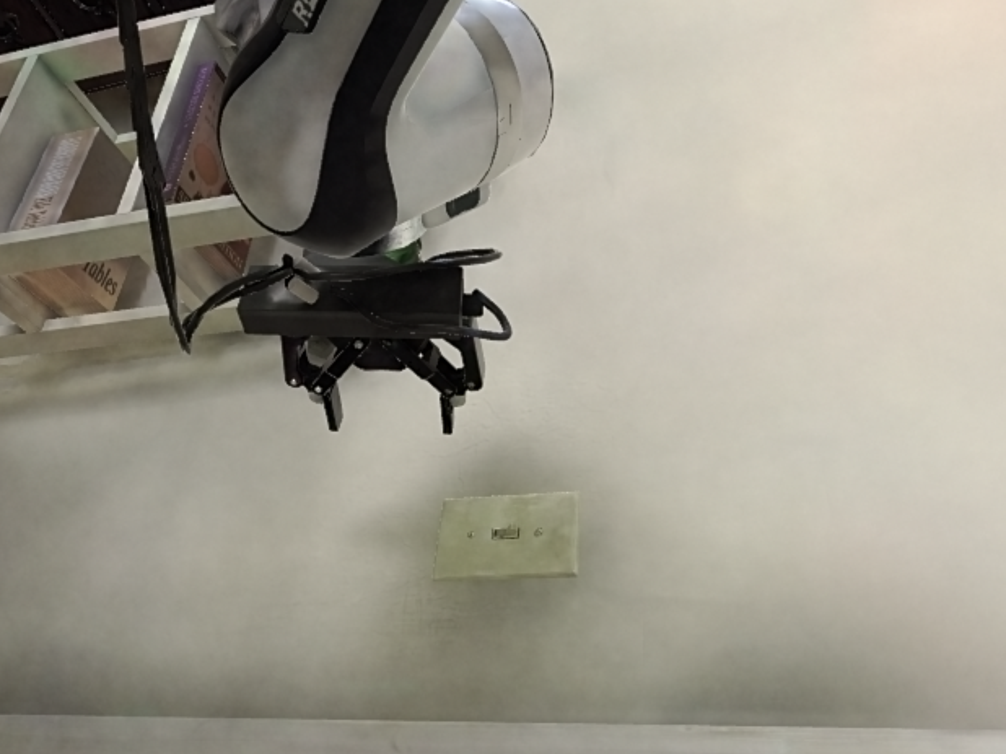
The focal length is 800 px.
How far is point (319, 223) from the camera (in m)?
0.361
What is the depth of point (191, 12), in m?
0.931
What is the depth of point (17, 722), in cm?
71.2
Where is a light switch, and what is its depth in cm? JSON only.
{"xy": [549, 554], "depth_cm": 66.3}
